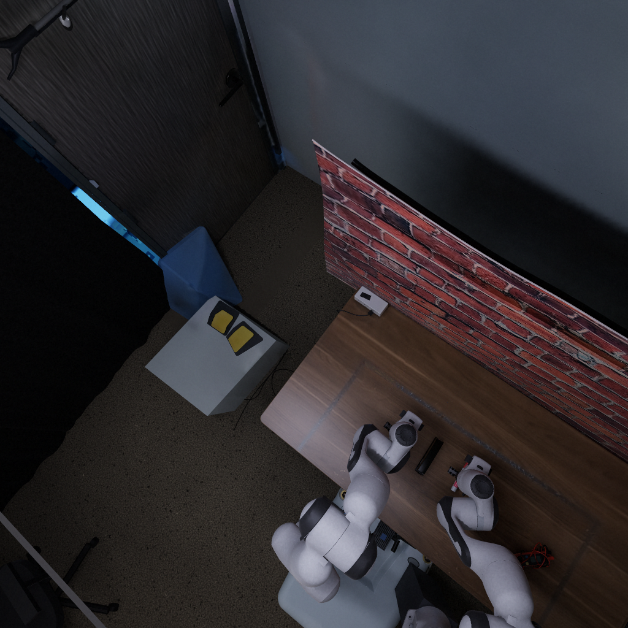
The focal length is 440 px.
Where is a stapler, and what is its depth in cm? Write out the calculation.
Pixel: (427, 457)
Edge pixels: (418, 473), (439, 439)
Span in pixels = √((439 - 418)² + (473 - 439)²) = 40 px
Real span ≈ 15.5 cm
Depth = focal length · real span / span in pixels = 440 · 15.5 / 40 = 170.5 cm
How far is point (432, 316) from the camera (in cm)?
162.0
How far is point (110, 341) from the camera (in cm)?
262.7
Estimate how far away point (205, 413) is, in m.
2.49
